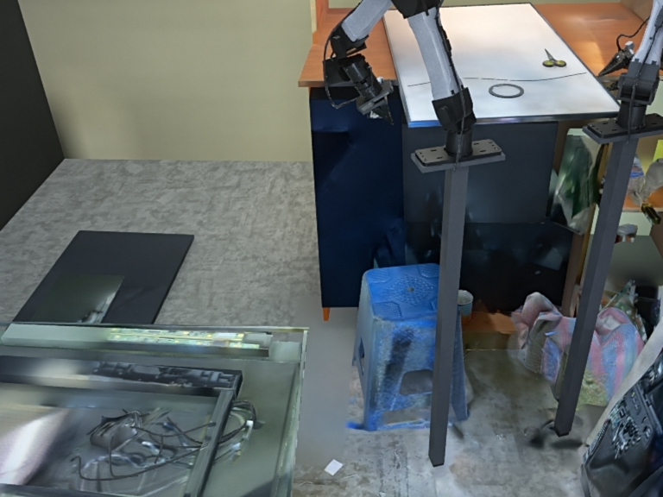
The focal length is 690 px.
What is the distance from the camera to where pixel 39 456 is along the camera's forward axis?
136.7cm

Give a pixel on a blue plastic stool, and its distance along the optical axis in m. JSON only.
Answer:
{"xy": [400, 313], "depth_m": 2.245}

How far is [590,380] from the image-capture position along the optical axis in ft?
8.04

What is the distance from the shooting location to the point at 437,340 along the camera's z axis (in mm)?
2020

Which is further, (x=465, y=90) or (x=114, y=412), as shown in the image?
(x=465, y=90)

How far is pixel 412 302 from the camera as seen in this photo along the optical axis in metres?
2.29

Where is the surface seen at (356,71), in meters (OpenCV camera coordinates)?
(0.062, -0.446, 1.740)

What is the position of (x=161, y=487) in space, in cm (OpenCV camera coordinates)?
(-31.7, 44.8, 129.4)

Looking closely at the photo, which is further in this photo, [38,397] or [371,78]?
[371,78]

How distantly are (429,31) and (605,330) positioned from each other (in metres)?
1.41

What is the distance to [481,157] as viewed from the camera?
165.0 centimetres

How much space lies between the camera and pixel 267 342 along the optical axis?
158.1cm

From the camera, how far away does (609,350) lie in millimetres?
2383

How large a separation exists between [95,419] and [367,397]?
1.16 metres

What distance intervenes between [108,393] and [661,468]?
1.41m

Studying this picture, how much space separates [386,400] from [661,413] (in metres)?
0.89

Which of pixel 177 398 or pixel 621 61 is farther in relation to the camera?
pixel 621 61

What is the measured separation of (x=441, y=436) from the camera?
2231 mm
